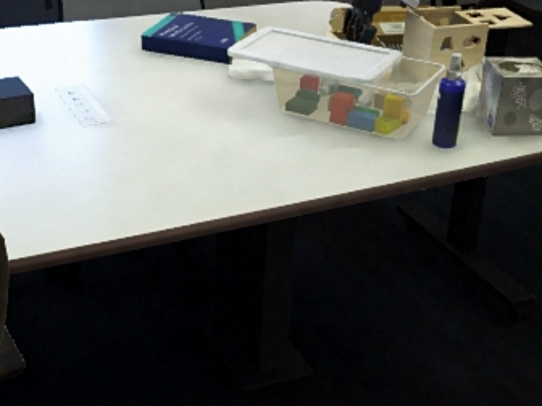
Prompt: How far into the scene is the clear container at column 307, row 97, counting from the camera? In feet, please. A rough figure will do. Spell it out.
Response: Seven feet.

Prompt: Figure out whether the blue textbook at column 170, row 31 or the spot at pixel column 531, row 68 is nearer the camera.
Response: The spot at pixel column 531, row 68.

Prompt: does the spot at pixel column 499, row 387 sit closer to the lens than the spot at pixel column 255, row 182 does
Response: No.

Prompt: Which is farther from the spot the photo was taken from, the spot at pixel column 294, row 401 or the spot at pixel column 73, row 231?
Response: The spot at pixel column 294, row 401.

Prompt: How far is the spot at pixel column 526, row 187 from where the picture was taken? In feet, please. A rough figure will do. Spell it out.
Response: Twelve feet.

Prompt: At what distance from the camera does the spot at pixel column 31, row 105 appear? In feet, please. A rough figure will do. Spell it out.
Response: Seven feet.

